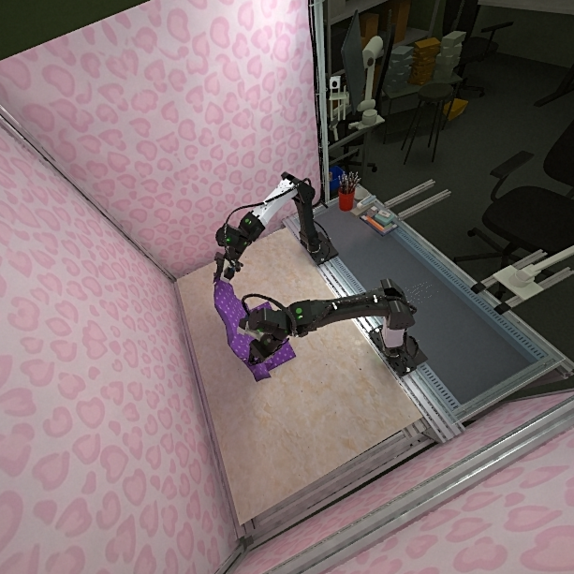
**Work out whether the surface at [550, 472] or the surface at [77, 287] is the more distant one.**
surface at [77, 287]

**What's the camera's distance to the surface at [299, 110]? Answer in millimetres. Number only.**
1064

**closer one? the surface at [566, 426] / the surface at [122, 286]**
surface at [566, 426]

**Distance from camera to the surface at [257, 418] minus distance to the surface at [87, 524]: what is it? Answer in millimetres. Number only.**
514

